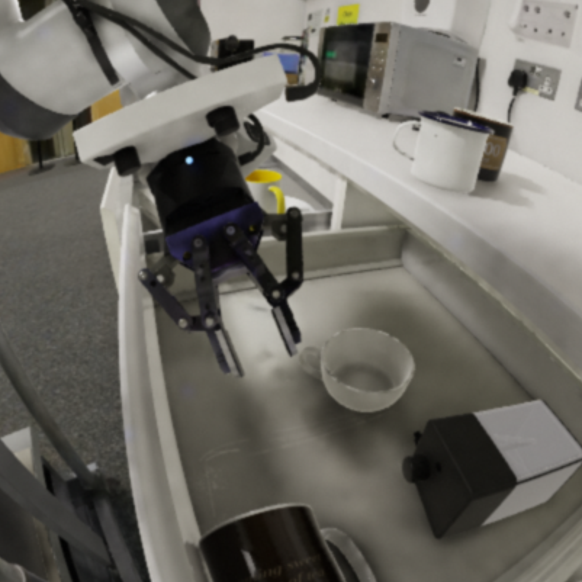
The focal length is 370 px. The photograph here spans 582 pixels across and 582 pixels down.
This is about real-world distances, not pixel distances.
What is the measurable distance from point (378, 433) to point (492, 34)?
104.0 centimetres

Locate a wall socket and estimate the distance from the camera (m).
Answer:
[539,86], 0.664 m

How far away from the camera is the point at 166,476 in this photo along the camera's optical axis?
183 mm

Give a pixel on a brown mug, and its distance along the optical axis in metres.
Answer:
[277, 553], 0.182 metres

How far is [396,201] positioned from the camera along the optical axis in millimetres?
409

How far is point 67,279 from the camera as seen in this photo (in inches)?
70.65

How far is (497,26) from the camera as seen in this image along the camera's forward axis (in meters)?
0.72

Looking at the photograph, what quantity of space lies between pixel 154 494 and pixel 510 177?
62.7 cm

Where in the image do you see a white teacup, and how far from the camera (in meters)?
(372, 369), 0.419 meters

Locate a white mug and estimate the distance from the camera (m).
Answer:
(453, 158), 0.365 m

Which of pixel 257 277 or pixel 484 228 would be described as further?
pixel 484 228

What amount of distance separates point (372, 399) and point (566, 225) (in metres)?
0.32

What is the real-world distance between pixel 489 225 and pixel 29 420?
146.2 centimetres

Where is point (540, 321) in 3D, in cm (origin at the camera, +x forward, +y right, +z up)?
(24.6, 19.6, -2.0)

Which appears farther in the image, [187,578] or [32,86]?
[32,86]

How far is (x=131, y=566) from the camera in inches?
25.05

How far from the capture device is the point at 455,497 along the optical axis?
0.23 meters

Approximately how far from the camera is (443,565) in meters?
0.24

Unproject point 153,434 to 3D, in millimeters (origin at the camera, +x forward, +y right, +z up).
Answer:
(203, -85, -85)

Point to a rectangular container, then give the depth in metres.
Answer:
(550, 444), 0.249 metres

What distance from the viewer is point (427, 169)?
389 millimetres

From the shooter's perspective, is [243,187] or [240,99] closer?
[240,99]
